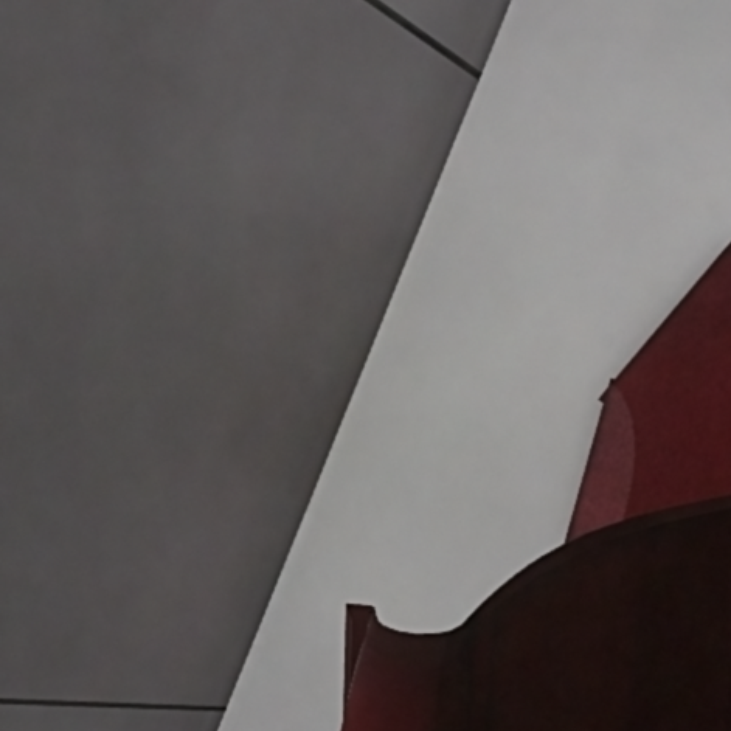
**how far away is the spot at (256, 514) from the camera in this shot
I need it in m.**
0.60 m

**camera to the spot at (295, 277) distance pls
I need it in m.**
0.56 m

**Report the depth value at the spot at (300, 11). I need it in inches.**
20 in

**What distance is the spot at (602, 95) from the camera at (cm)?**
53 cm

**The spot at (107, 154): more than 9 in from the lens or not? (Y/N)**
Y

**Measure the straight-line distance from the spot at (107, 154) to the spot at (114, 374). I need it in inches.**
4 in

